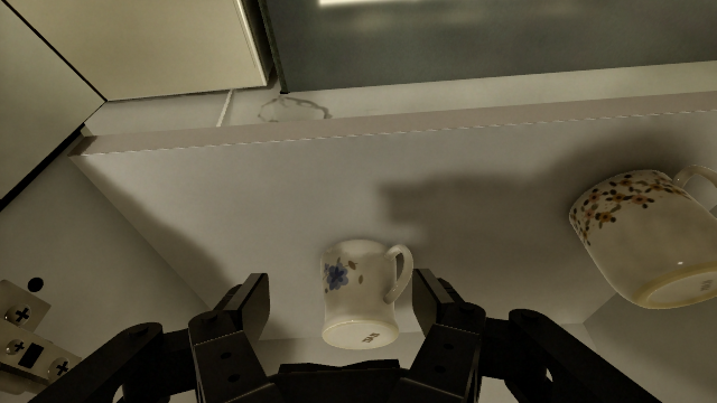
> What is the Euclidean distance from the gripper fingertips to point 220,150?
Roughly 10.6 centimetres.
> How far forward is the white cup near 661,226, measured from the fingertips along where the gripper points?
Roughly 1.8 centimetres.
> For alignment with point 497,190, how much vertical motion in the tool frame does the gripper need?
Up by 3.9 centimetres.
> how far forward must the claw go to be level with point 303,186
Roughly 6.2 centimetres.
> Does the hand's line of travel pass point 303,186 at a distance of 3.4 centimetres or less? Return a boolean.
False
> Work out whether, in its camera frame, the gripper shifts up or down to point straight at the white cup near 661,226.
Up.
